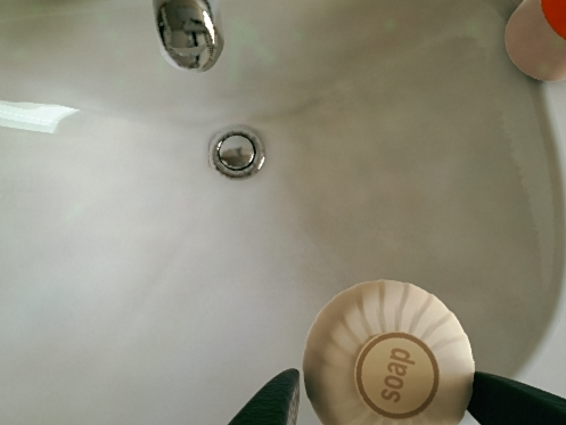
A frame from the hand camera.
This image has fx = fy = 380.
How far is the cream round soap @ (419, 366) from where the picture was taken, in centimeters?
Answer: Somewhere near 12.5 cm.
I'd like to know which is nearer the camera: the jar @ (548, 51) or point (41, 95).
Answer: The jar @ (548, 51) sits closer.
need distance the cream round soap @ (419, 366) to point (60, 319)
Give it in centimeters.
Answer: Best guess: 26.1 cm.
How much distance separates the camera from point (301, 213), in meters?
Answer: It's about 0.350 m away.
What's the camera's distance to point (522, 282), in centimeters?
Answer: It's roughly 23.2 cm from the lens.
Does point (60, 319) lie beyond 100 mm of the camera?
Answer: Yes.
